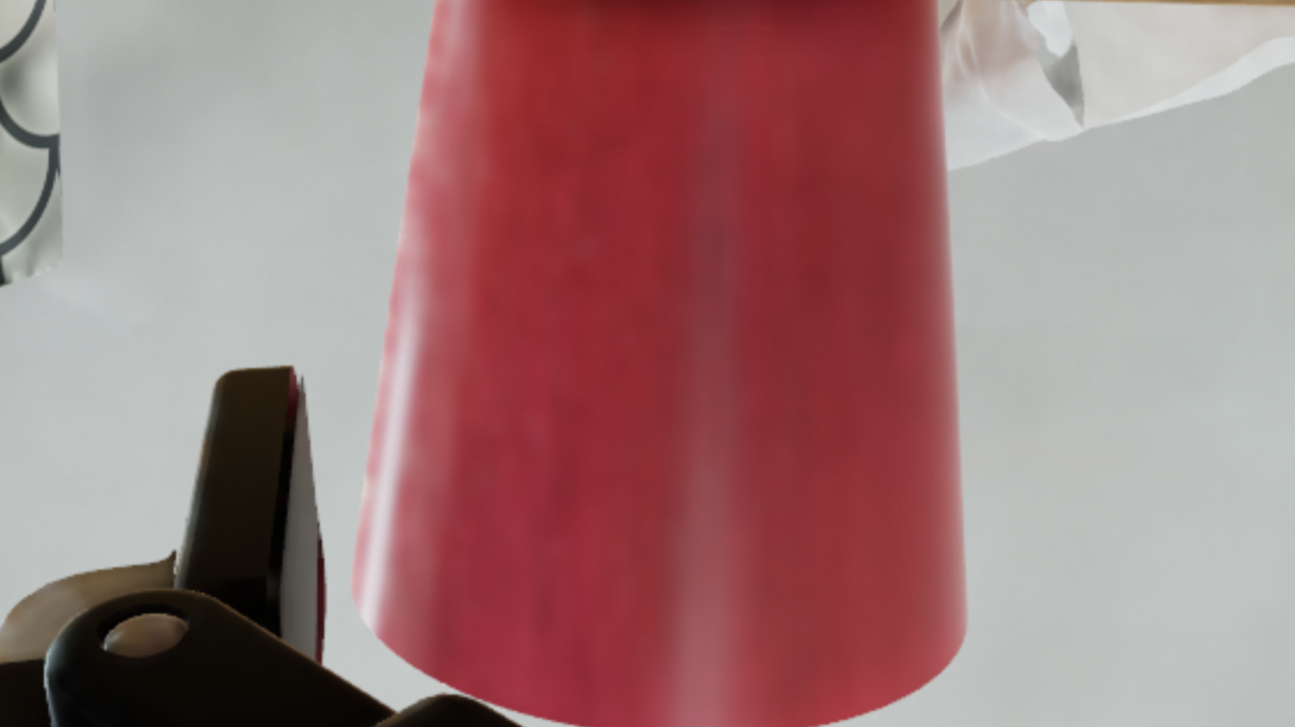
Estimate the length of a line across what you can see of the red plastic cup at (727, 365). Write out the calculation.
True span ~ 6.6 cm
Opposite edges: (382, 356), (956, 371)
Apparent span = sqrt((956 - 382)**2 + (371 - 356)**2) = 574 px
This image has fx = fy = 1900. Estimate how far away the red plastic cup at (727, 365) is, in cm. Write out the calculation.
Depth = focal length * true span / apparent span = 1900 * 6.6 / 574 = 21.8 cm
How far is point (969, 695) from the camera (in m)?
0.754
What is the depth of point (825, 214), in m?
0.199
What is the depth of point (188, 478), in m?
0.725
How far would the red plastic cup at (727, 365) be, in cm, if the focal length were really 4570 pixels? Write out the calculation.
Depth = focal length * true span / apparent span = 4570 * 6.6 / 574 = 52.5 cm
